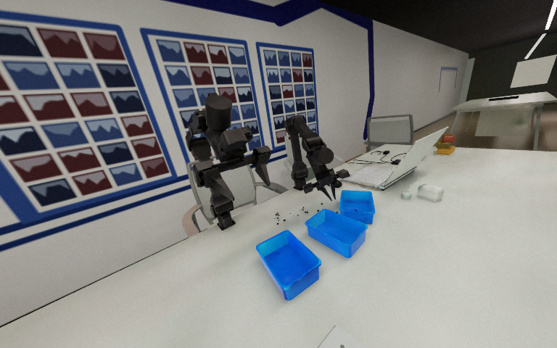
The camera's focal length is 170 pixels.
Q1. Is the distance from the camera to the blue plastic bin at pixel (329, 222) smaller than the distance from the camera to the laptop at pixel (369, 177)? Answer yes or no.
A1. Yes.

Q2. Tell me the distance from the camera to the spot at (513, 332).
A2. 29.5 centimetres.

Q3. Work out how far the spot at (295, 230) is from the spot at (332, 310).
A3. 28.8 centimetres.

Q4. Distance of the spot at (233, 263) from the lens?
A4. 53.0 centimetres.

Q5. Length of the straight line joining the white case at pixel (423, 192) and the laptop at pixel (369, 177)?
A5. 25.1 centimetres.

Q6. Of the spot at (223, 288) and the white case at pixel (423, 192), which sits deeper in the scene?
A6. The white case at pixel (423, 192).

